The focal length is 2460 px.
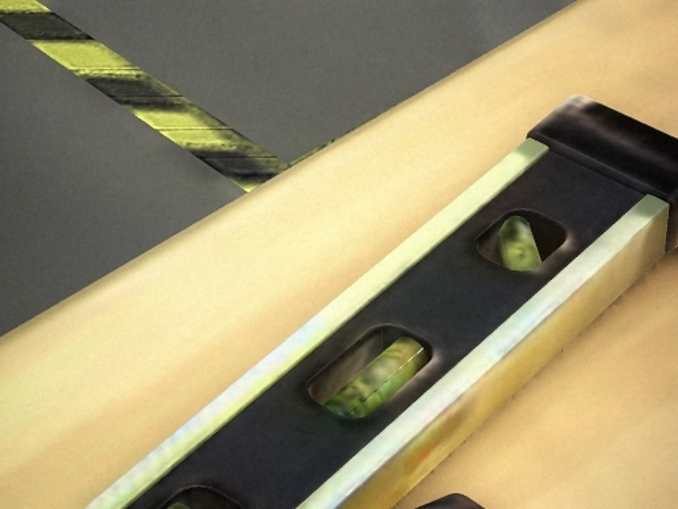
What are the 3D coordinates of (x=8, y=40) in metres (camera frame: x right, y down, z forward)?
(-0.320, -0.207, 2.386)

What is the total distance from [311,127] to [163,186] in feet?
0.515

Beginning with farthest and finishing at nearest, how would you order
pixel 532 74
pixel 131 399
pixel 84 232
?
pixel 84 232
pixel 532 74
pixel 131 399

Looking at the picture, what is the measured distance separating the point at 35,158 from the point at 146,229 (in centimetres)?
14.7

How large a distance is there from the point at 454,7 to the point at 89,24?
359mm

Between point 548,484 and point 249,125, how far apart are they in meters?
1.745

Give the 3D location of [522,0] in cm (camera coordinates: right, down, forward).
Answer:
(18.1, -25.0, 243.1)

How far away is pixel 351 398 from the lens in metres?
0.554

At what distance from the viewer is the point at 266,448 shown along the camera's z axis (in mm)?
541

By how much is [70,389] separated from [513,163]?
0.123 m

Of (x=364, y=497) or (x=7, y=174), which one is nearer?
(x=364, y=497)

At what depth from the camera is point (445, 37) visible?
7.827 feet

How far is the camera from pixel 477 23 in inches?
94.61

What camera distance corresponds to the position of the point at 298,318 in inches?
23.49

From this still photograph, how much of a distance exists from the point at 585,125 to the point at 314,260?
7.6cm

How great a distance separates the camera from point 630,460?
559 mm

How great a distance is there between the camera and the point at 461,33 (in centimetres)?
239.0

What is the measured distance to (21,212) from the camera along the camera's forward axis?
2.195m

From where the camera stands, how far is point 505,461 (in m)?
0.560

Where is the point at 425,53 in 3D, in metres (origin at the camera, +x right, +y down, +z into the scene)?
(0.083, -0.193, 2.367)

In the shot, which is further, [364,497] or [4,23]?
[4,23]

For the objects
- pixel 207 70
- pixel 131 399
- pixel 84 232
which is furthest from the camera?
pixel 207 70

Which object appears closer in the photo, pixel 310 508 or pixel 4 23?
pixel 310 508
